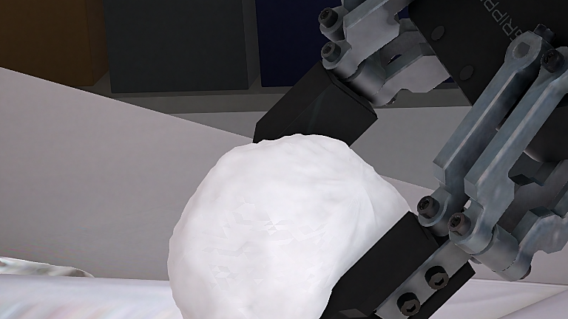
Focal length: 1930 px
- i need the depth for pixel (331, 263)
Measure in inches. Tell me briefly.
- Depth: 19.5 in.
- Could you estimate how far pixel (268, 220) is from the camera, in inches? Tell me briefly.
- Depth: 19.5 in.
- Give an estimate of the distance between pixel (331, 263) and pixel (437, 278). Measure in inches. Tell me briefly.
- approx 1.1 in
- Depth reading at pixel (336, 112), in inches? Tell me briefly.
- 21.4 in.
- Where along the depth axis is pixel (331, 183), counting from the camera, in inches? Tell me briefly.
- About 19.8 in.
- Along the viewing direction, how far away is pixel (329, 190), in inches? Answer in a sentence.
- I'd estimate 19.8 in.
